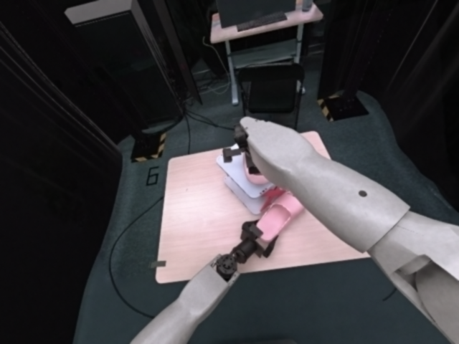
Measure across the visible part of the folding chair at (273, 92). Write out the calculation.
Physical size ≈ 45.9 cm
Endpoints: (240, 87), (301, 97)
Size in pixels = √((301 − 240)² + (97 − 87)²) = 62 px
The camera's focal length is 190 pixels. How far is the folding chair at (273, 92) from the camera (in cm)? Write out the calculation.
Distance from the camera = focal length × physical size / size in pixels = 190 × 45.9 / 62 = 140.7 cm
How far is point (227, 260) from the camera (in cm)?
58.9
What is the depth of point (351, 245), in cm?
28.2
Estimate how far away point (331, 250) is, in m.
0.661
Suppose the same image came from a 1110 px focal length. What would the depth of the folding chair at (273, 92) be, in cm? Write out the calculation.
Distance from the camera = focal length × physical size / size in pixels = 1110 × 45.9 / 62 = 821.8 cm
